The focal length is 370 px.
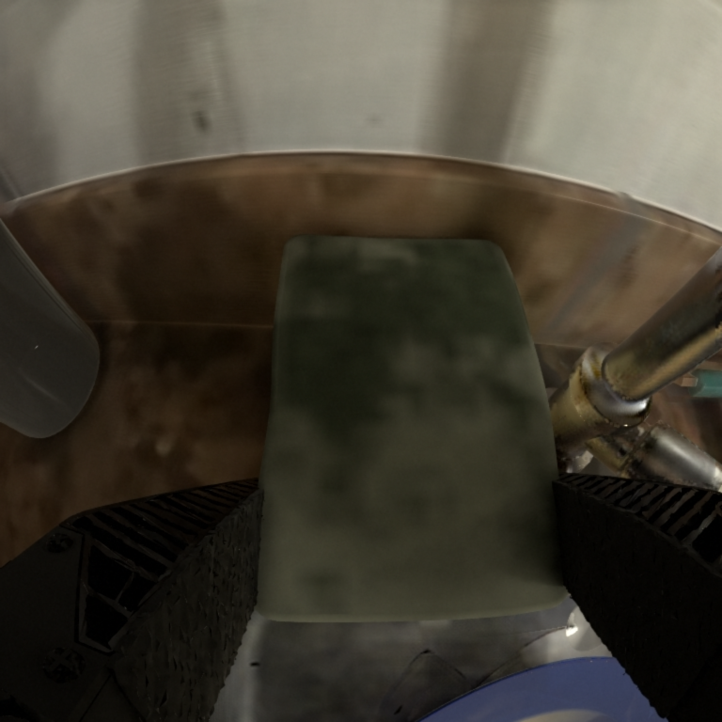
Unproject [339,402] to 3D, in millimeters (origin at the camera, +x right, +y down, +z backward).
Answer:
(-5, 9, -84)

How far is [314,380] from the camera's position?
0.087m

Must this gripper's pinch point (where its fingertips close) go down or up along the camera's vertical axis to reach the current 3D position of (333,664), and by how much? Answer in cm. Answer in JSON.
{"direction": "down", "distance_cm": 17.7}

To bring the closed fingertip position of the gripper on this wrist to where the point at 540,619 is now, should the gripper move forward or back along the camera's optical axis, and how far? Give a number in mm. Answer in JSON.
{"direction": "forward", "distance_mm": 114}

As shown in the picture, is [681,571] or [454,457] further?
[454,457]

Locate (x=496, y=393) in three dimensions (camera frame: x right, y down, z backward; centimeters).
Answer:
(3.2, 0.8, -8.5)

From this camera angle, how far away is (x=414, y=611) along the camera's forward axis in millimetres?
62

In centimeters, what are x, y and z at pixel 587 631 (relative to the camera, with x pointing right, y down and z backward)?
(17.7, 21.1, -20.0)

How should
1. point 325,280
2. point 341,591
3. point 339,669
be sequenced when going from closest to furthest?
point 341,591 → point 325,280 → point 339,669

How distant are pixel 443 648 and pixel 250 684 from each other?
0.140m

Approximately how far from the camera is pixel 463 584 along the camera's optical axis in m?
0.064

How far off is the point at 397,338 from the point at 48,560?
0.085 meters

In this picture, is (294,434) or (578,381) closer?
(294,434)

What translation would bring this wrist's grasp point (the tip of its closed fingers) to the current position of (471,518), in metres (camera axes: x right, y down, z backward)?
(0.012, -0.001, 0.026)

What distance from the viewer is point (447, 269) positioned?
104 millimetres

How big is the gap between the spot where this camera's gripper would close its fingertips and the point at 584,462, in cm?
9.0

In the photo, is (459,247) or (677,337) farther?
(459,247)

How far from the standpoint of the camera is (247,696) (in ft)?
0.593

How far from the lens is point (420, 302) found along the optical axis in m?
0.098

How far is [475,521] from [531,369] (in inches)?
1.60

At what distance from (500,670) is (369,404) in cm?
26.1

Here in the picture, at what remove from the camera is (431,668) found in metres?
0.197

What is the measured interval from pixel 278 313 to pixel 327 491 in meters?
0.048

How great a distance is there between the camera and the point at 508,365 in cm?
8.9

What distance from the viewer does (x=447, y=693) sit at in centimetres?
18.6

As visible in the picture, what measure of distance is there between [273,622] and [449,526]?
0.223 meters

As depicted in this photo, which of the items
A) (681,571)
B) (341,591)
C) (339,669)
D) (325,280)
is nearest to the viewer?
(681,571)
